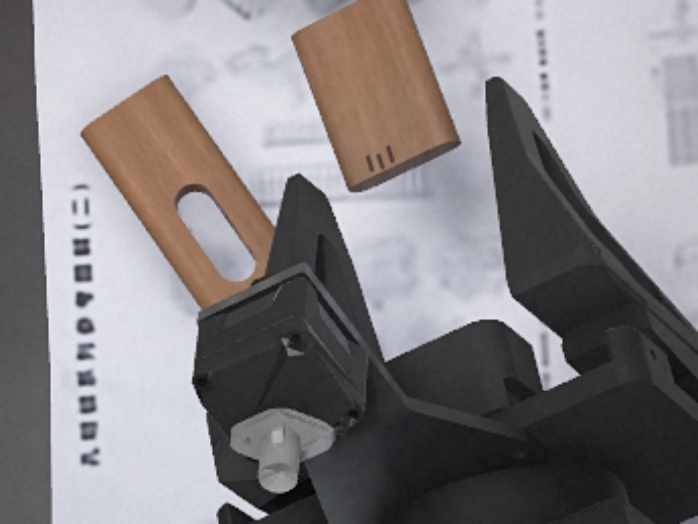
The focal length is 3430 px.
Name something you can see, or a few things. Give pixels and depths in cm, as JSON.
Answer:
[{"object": "wooden burr stick", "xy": [373, 114], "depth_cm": 78.6}]

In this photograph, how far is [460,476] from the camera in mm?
704

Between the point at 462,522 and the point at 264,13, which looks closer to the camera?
the point at 462,522

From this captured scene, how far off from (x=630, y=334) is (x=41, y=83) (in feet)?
0.927

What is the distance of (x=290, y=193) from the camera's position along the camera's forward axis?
2.567ft

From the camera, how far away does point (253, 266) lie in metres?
0.923

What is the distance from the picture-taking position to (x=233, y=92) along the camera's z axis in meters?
0.935

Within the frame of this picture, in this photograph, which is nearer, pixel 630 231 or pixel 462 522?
pixel 462 522

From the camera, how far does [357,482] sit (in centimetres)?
69.8

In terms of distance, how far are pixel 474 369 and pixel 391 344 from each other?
0.691 ft

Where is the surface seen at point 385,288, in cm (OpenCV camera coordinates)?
(1.0, 0.7, 92.1)

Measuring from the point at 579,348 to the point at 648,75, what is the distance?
0.223 m

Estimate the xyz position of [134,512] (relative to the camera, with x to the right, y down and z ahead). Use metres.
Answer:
(-0.057, 0.066, 0.907)

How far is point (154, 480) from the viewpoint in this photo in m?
0.910

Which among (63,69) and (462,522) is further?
(63,69)

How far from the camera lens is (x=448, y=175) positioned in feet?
3.043

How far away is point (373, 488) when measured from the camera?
0.701m

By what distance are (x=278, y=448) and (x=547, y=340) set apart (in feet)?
0.918
